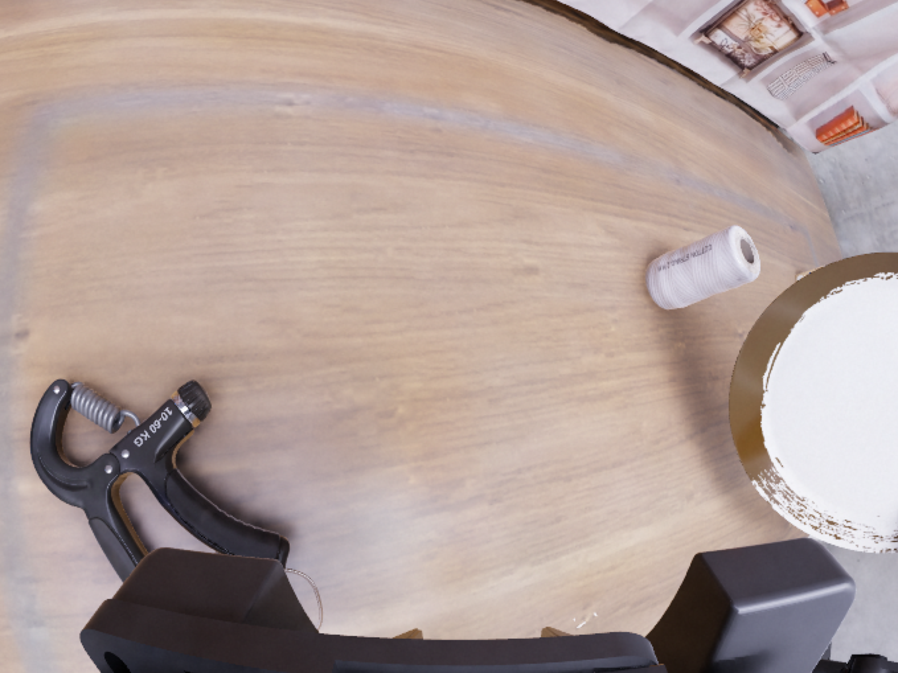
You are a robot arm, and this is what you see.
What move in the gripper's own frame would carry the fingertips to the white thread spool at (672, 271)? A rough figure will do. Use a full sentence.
For the jaws to reach the white thread spool, they need to travel 17cm right, 9cm up and 29cm forward.
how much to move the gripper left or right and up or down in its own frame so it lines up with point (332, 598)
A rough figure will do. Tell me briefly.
Move 8cm left and 7cm down.
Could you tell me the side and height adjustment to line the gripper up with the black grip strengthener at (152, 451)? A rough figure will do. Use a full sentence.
The gripper is lined up with the black grip strengthener once it moves 16cm left and 3cm up.
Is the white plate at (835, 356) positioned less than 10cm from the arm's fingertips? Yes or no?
No
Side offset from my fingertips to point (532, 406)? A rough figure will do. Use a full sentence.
The lateral move that lines the hand up with point (532, 406) is 4cm right.
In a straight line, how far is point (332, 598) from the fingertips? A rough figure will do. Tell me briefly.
Point (332, 598) lies roughly 14cm from the fingertips.
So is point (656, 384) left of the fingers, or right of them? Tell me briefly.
Relative to the gripper, point (656, 384) is on the right.
